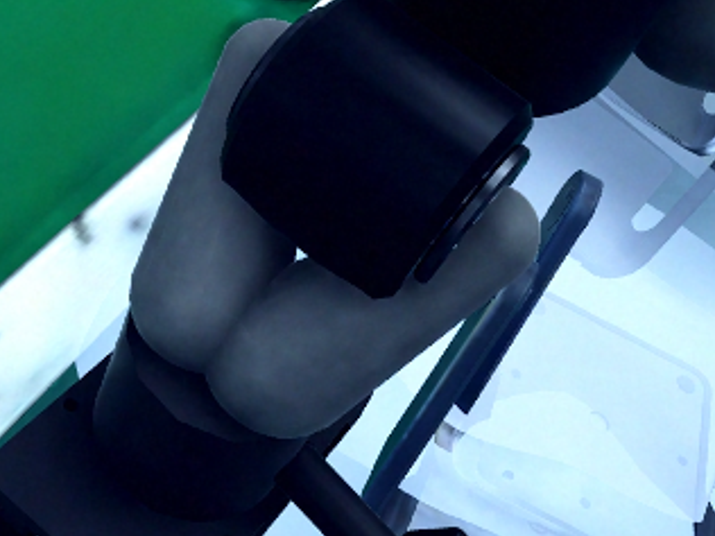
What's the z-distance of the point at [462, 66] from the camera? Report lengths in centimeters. 21.7cm
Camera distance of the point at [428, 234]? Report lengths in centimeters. 20.6cm
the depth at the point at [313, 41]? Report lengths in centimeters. 20.8cm
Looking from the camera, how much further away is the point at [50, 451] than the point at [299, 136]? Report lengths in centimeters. 5.4cm
